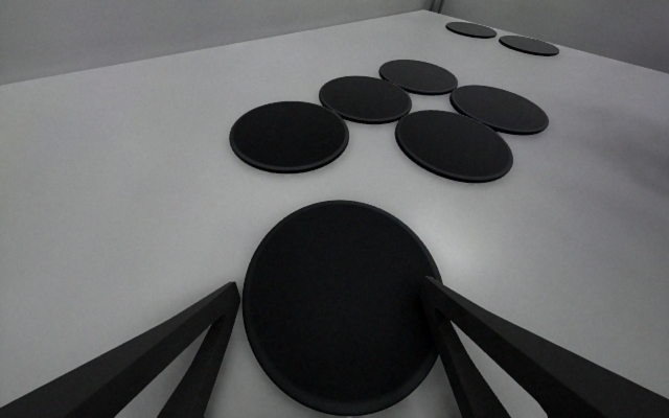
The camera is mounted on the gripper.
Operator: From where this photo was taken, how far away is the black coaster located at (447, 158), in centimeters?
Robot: About 18.3 cm
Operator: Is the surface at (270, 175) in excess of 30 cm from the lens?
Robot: No
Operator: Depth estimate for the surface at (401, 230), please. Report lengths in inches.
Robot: About 5.3 in
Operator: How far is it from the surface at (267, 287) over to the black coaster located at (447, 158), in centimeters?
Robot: About 18.0 cm
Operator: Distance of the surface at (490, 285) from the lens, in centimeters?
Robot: About 12.1 cm
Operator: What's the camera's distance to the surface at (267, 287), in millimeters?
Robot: About 109 mm
